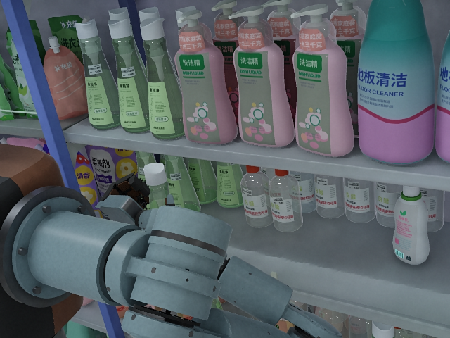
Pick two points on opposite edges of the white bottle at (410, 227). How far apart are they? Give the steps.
True size ≈ 6.0 cm
Endpoints: (395, 227), (426, 227)
Size in the image = 426 − 395 = 31 px
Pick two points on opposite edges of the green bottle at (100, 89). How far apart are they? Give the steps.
True size ≈ 22.9 cm
Endpoints: (90, 20), (107, 129)
Size in the image = √((107 − 90)² + (129 − 20)²) = 110 px
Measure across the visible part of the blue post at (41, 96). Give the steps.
True size ≈ 4.0 cm
Endpoints: (32, 99), (51, 93)
Size in the image = √((51 − 32)² + (99 − 93)²) = 20 px
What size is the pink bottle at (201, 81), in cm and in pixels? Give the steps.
True size ≈ 24.4 cm
Endpoints: (189, 11), (213, 144)
Size in the image = √((213 − 189)² + (144 − 11)²) = 135 px
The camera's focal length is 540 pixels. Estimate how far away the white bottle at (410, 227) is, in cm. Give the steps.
Depth = focal length × true size / size in the image = 540 × 6.0 / 31 = 104.5 cm
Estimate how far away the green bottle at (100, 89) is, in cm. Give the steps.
Depth = focal length × true size / size in the image = 540 × 22.9 / 110 = 112.4 cm
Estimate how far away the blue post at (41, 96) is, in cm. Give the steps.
Depth = focal length × true size / size in the image = 540 × 4.0 / 20 = 108.0 cm
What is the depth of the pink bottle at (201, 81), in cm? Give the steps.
Depth = focal length × true size / size in the image = 540 × 24.4 / 135 = 97.6 cm
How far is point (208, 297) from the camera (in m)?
0.61
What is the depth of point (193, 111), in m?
1.01
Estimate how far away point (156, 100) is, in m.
1.05
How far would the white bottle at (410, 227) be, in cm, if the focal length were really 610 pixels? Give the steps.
Depth = focal length × true size / size in the image = 610 × 6.0 / 31 = 118.1 cm
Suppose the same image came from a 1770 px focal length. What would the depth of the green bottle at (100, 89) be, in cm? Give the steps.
Depth = focal length × true size / size in the image = 1770 × 22.9 / 110 = 368.5 cm
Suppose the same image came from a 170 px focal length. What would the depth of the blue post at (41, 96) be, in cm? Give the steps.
Depth = focal length × true size / size in the image = 170 × 4.0 / 20 = 34.0 cm
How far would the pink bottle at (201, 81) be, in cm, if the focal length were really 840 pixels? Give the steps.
Depth = focal length × true size / size in the image = 840 × 24.4 / 135 = 151.8 cm
